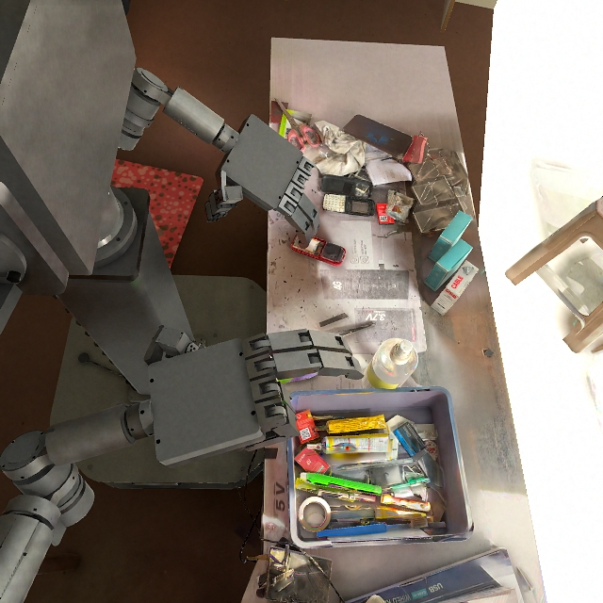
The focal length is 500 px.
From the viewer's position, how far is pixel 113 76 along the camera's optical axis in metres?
0.566

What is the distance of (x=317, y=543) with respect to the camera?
2.483 ft

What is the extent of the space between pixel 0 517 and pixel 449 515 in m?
0.653

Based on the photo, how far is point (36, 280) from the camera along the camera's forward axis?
1.444 ft

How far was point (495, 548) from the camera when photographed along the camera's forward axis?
0.832m

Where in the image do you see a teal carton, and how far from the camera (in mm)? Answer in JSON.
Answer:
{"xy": [440, 275], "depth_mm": 983}

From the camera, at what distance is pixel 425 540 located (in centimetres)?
76.8

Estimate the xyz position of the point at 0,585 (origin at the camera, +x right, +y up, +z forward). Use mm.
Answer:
(-301, -284, 504)

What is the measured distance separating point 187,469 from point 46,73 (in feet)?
3.302

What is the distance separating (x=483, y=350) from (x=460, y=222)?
257 mm

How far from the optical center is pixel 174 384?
0.602m

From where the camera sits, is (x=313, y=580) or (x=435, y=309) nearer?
(x=313, y=580)

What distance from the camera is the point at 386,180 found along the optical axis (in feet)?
3.730

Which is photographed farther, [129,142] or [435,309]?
[435,309]

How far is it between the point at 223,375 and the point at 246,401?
4.5 centimetres

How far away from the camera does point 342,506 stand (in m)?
0.842

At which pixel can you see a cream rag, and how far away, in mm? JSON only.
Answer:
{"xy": [348, 159], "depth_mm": 1136}

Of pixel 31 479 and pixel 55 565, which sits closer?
pixel 31 479

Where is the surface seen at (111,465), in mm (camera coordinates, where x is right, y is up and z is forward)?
(-456, -394, 1209)

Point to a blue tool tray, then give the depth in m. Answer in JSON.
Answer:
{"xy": [365, 403], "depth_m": 0.900}

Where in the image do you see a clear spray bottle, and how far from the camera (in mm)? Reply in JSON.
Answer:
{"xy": [392, 371], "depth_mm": 812}
